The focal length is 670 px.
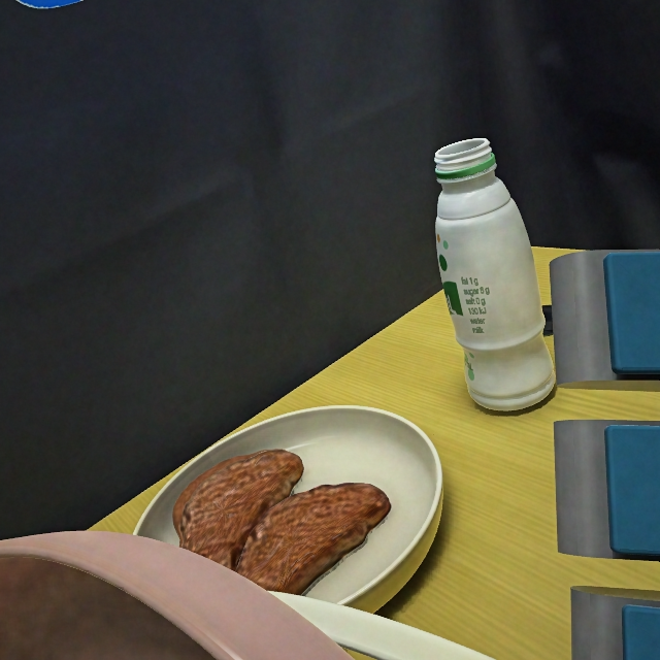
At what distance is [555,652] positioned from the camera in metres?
0.319

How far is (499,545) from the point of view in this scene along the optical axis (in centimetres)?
38.8

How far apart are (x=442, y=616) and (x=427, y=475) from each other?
10.6 centimetres

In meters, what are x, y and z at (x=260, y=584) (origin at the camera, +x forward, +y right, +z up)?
(0.391, -0.041, -0.149)

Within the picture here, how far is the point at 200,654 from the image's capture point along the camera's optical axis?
5.56 inches

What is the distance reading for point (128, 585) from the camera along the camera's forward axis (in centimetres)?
10.8

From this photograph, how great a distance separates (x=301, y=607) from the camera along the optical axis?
0.209 metres

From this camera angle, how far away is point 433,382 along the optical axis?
57.0 centimetres

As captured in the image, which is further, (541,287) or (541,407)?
(541,287)

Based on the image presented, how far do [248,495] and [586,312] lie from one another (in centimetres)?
38.2

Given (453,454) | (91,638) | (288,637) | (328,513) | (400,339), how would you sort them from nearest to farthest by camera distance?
(288,637) → (91,638) → (328,513) → (453,454) → (400,339)

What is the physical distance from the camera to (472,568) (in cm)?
37.9

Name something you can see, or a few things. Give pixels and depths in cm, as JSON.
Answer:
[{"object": "brown steak", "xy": [315, 524], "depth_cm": 42.3}]

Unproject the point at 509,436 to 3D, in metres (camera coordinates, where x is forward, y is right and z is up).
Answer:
(0.474, 0.128, -0.076)

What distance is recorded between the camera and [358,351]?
664 millimetres

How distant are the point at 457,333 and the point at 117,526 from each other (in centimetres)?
30.1

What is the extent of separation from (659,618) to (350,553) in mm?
315

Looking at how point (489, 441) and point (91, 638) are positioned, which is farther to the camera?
point (489, 441)
